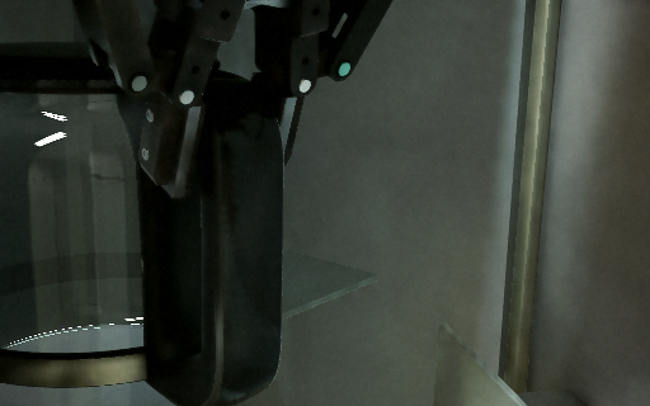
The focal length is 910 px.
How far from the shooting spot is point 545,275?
0.55 m

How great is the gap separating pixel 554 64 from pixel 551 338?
0.530ft

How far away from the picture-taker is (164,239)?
1.199ft

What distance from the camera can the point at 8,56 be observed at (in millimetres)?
358

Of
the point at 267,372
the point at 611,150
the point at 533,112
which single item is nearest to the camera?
the point at 267,372

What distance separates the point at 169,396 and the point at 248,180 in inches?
3.99

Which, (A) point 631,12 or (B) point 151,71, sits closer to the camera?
(B) point 151,71

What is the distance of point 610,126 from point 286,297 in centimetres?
22.0

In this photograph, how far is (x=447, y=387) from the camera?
48.2cm

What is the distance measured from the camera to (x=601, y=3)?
1.559 feet

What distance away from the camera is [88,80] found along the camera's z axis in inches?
14.09

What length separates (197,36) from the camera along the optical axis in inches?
11.43

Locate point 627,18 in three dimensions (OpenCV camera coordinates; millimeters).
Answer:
(151, -92, 452)

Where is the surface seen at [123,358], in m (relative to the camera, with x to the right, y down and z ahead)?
(-0.082, 0.064, 0.371)

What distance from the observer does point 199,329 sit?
15.06 inches

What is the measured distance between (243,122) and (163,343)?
10.6 cm

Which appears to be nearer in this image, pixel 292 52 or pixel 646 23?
pixel 292 52

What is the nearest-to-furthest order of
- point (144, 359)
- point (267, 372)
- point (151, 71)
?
1. point (151, 71)
2. point (267, 372)
3. point (144, 359)

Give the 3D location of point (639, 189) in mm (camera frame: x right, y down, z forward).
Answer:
(155, -7, 447)

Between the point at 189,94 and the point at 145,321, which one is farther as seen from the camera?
the point at 145,321

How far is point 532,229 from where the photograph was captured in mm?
545

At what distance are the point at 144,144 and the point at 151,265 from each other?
63 mm

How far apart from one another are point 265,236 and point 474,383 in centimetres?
16.7
